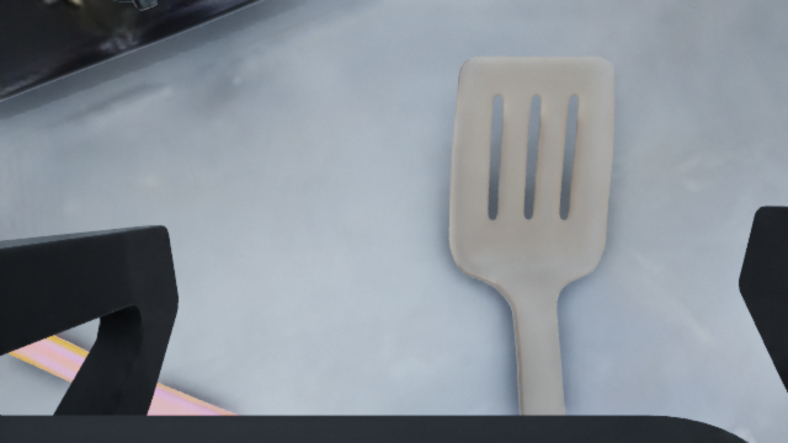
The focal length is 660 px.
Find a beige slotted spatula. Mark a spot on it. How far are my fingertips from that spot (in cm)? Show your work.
Where the fingertips would meet: pixel (459, 256), depth ≈ 10.2 cm
Beige slotted spatula: pixel (486, 247), depth ≈ 31.8 cm
Ahead = object depth - fingertip depth = 31.8 - 10.2 = 21.6 cm
Right of the fingertips ≈ 3.5 cm
Down from the fingertips ≈ 0.7 cm
Distance = √(ahead² + right² + down²) = √(21.6² + 3.5² + 0.7²) = 21.9 cm
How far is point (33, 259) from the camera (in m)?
0.064
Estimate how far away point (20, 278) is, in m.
0.062
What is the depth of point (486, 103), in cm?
29.8
